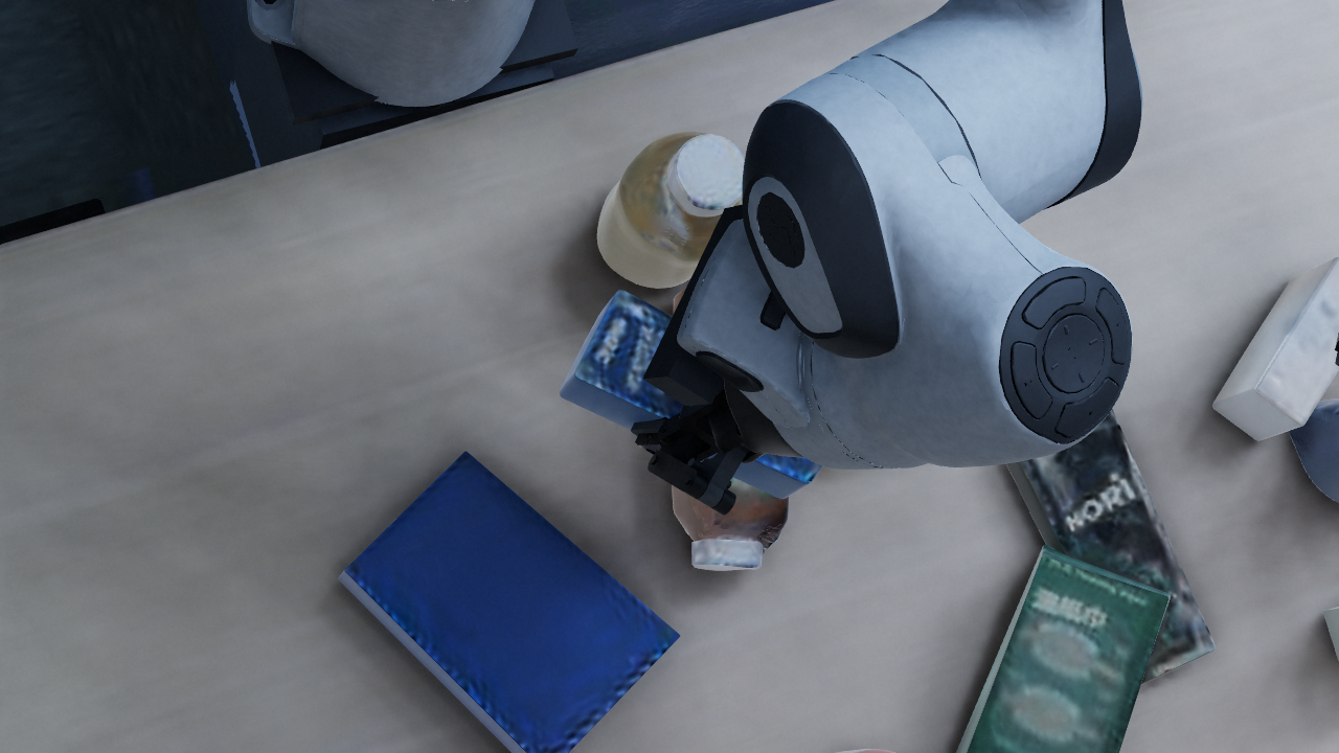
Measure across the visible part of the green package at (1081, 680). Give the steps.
Real size ~ 8.1 cm
Opposite edges: (1000, 648), (1135, 701)
Apparent size = sqrt((1135 - 1000)**2 + (701 - 648)**2) = 145 px
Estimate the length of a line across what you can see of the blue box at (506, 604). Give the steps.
Real size ~ 15.4 cm
Opposite edges: (409, 507), (610, 708)
Apparent size = sqrt((610 - 409)**2 + (708 - 507)**2) = 284 px
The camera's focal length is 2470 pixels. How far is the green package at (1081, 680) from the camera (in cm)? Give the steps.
Depth = focal length * real size / apparent size = 2470 * 8.1 / 145 = 138.0 cm
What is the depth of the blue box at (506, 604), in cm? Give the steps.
Depth = focal length * real size / apparent size = 2470 * 15.4 / 284 = 133.9 cm
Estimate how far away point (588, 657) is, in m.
1.337
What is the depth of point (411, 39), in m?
1.336
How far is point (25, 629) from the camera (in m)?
1.324
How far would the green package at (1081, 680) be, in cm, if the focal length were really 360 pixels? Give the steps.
Depth = focal length * real size / apparent size = 360 * 8.1 / 145 = 20.1 cm
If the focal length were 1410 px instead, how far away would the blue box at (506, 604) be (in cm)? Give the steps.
Depth = focal length * real size / apparent size = 1410 * 15.4 / 284 = 76.5 cm
